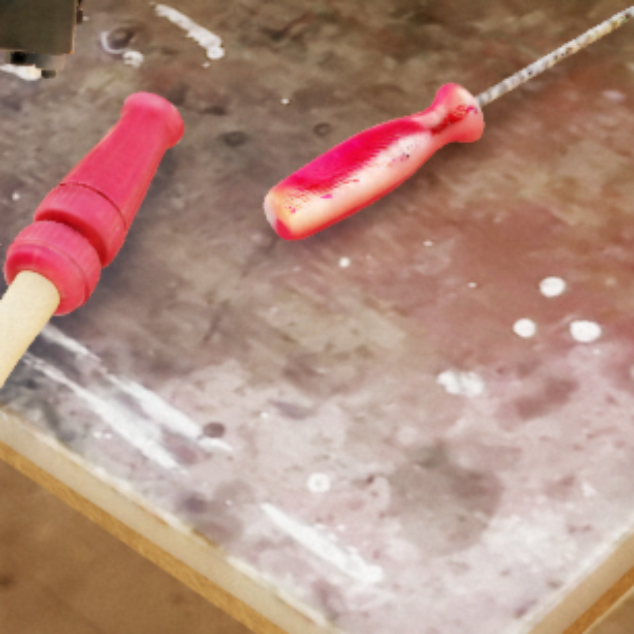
The red spray nozzle near (127,168) and the red handled screwdriver near (378,153) are 9 cm apart.
The point at (174,131) and the point at (77,217) are 7 cm apart.
The point at (40,213) and the point at (281,219) are 9 cm apart.
The point at (308,197) and the point at (50,302) are 10 cm apart.
The camera sees the point at (50,209) at a depth of 169 cm.
The z-distance from the camera to the red handled screwdriver near (378,153) is 171 cm.
The range from the camera to the red spray nozzle near (127,168) is 170 cm.
